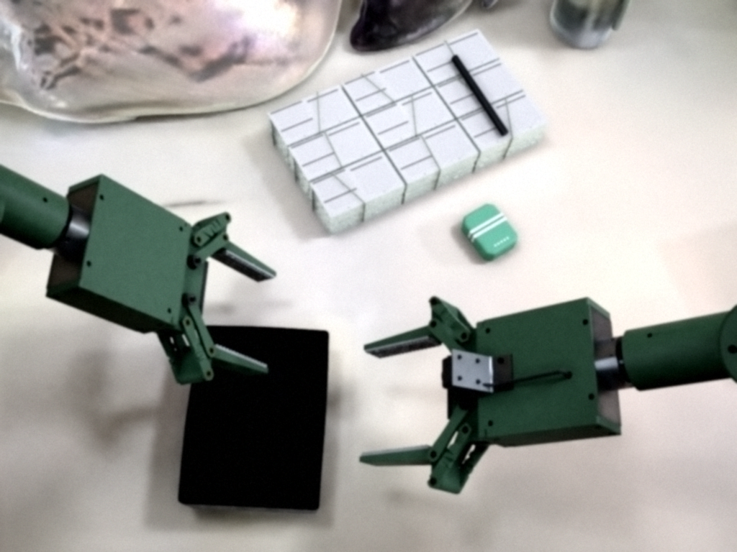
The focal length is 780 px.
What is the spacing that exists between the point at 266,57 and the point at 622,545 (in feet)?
2.028

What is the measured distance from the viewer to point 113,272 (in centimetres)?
57.2

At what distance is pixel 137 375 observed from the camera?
767mm

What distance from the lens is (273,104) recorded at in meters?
0.900

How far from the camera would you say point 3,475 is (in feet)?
2.378

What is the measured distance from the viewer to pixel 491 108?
84.0 cm

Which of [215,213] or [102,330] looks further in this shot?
[215,213]

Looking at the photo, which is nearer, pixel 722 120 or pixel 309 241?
pixel 309 241

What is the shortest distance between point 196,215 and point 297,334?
0.188 meters

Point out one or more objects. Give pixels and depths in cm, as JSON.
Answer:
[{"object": "green charging case", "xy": [499, 238], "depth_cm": 81.5}]

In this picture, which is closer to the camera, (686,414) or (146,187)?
(686,414)

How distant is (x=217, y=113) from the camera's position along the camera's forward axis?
35.13 inches

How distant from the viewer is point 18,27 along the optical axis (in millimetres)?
786

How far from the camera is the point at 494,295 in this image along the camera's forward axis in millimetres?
811

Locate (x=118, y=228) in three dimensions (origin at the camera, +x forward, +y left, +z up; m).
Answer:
(0.584, 0.187, 0.036)

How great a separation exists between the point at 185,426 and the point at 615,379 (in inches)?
14.93

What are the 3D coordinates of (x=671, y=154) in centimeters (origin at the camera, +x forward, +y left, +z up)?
(88.7, -34.5, 13.9)

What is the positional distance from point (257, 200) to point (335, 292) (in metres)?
0.137
